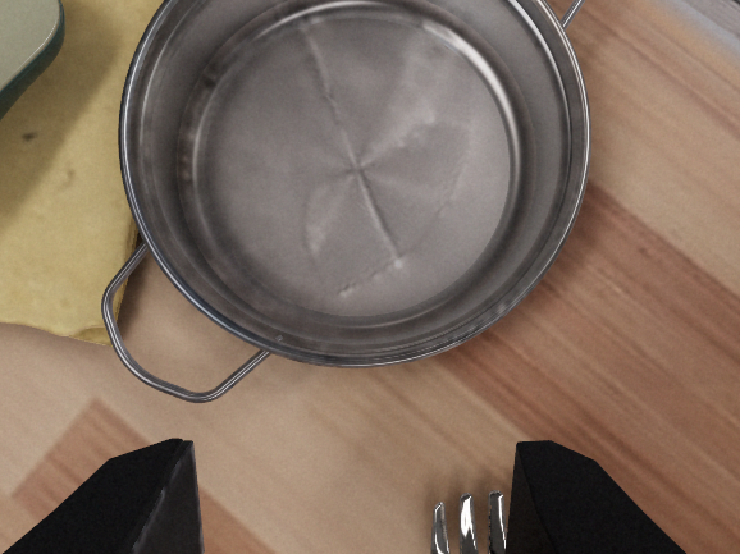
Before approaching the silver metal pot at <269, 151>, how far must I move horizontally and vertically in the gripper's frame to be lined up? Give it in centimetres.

Left by 2.2 cm and up by 4.3 cm

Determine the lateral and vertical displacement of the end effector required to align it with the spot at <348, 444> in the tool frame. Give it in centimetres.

Left by 0.1 cm and down by 2.3 cm

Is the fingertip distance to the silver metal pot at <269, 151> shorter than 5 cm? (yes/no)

No

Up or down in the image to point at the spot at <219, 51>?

Up

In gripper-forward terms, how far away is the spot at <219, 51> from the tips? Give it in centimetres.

Approx. 8.3 cm

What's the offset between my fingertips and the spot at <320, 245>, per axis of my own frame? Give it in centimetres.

Left by 0.9 cm, up by 2.2 cm and forward by 6.7 cm

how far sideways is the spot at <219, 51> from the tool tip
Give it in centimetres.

Left by 3.4 cm

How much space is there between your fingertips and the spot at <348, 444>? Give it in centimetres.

Approx. 5.3 cm

